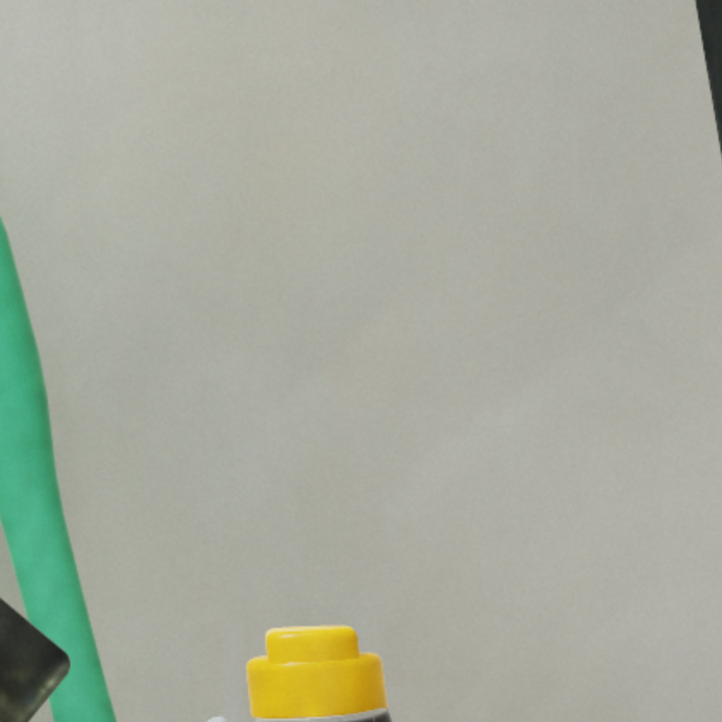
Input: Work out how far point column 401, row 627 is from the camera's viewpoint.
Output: approx. 1.56 m
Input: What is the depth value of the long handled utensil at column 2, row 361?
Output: approx. 1.30 m
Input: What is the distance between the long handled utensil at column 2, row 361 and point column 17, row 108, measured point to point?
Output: approx. 0.12 m
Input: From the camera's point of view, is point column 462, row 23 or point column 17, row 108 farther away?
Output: point column 462, row 23
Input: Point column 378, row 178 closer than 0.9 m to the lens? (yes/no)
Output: no
